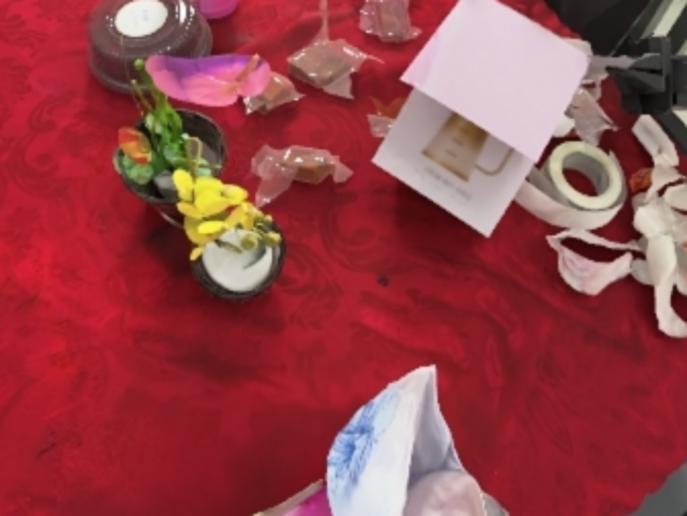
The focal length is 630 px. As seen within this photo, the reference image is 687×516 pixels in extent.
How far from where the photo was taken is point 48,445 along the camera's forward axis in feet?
2.28

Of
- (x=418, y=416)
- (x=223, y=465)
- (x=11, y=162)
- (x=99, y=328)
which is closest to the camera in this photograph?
(x=418, y=416)

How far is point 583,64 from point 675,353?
446 mm

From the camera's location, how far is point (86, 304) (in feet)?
2.53

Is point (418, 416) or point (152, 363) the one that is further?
point (152, 363)

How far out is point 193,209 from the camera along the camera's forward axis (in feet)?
1.88

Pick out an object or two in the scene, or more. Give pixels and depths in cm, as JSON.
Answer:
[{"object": "wrapped brown sweet", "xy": [387, 21], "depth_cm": 97.8}, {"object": "open cardboard box", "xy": [456, 138], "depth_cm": 71.9}, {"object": "white label roll", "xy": [593, 156], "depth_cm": 89.1}]

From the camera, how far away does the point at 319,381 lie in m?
0.77

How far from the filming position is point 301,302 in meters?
0.81

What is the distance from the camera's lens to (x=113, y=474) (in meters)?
0.69

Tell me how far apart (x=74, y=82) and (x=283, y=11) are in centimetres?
36.8

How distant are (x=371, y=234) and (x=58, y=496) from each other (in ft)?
1.74

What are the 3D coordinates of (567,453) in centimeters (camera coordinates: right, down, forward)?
(29.2, 25.2, 75.8)

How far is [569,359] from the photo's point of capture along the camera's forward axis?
0.81 m

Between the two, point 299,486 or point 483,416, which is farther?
point 483,416

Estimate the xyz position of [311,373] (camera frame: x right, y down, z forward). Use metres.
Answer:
(-0.038, 0.142, 0.768)

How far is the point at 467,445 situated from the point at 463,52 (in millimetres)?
461

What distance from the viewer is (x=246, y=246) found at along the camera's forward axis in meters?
0.60
